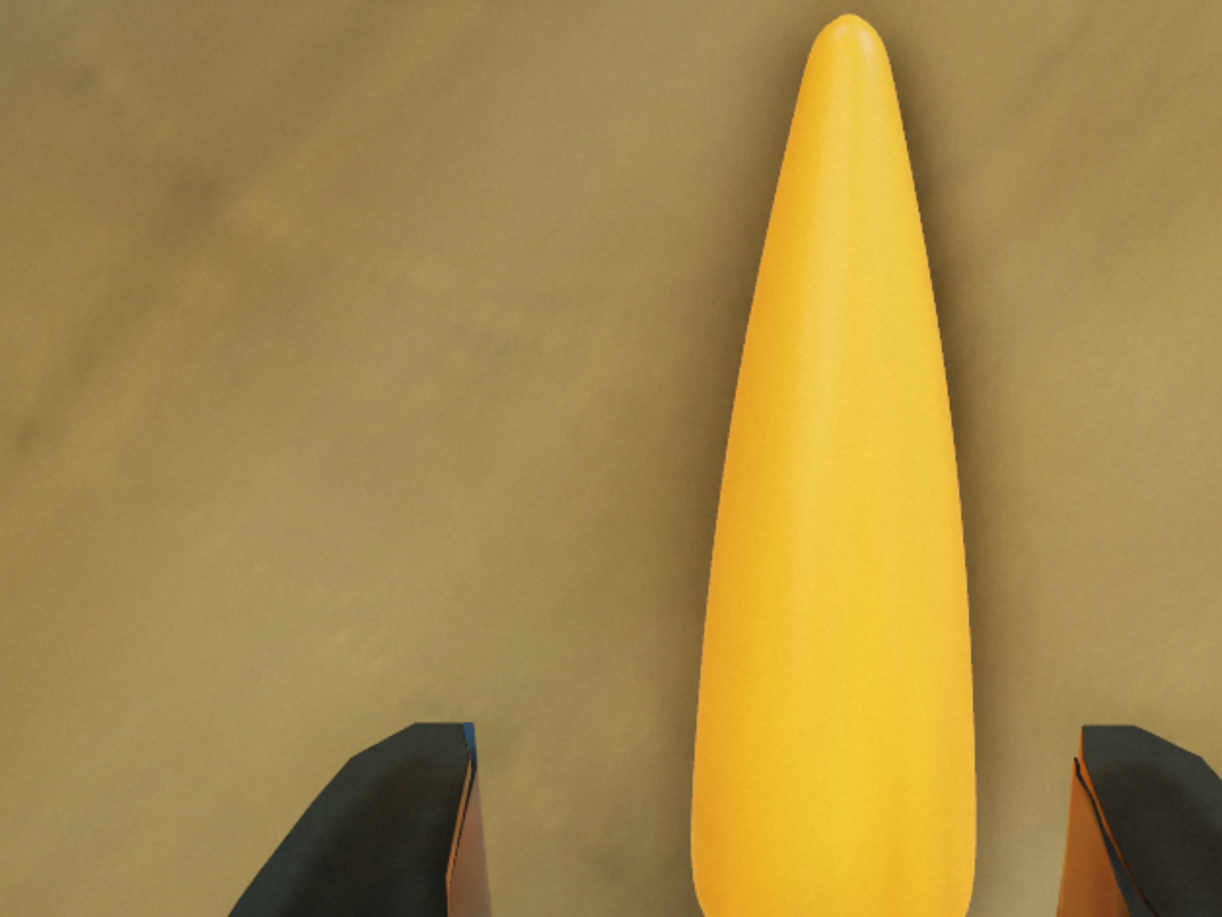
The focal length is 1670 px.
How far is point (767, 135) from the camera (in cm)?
16.9
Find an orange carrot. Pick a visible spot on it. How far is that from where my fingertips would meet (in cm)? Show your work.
Where the fingertips would meet: at (776, 838), depth ≈ 15.8 cm
Orange carrot: at (804, 851), depth ≈ 16.6 cm
Forward = object depth - fingertip depth = 16.6 - 15.8 = 0.8 cm
Right of the fingertips ≈ 0.3 cm
Down from the fingertips ≈ 0.3 cm
Distance = √(forward² + right² + down²) = √(0.8² + 0.3² + 0.3²) = 0.9 cm
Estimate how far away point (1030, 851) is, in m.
0.198
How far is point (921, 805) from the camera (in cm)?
16.7
